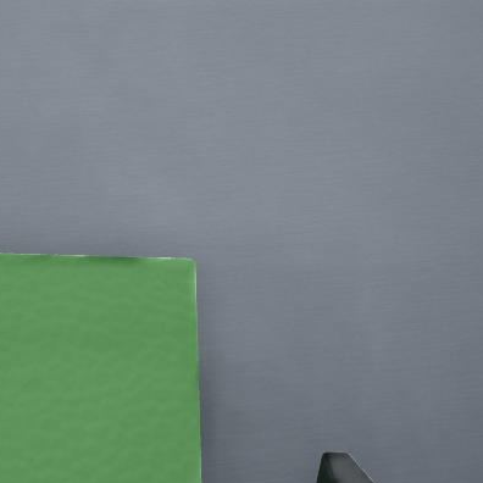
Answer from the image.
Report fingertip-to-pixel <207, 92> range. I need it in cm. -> 15.7 centimetres
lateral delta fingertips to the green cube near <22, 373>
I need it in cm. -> Left by 1.7 centimetres
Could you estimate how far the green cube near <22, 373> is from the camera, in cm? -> 16.5 centimetres
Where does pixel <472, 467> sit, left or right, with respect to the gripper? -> Right
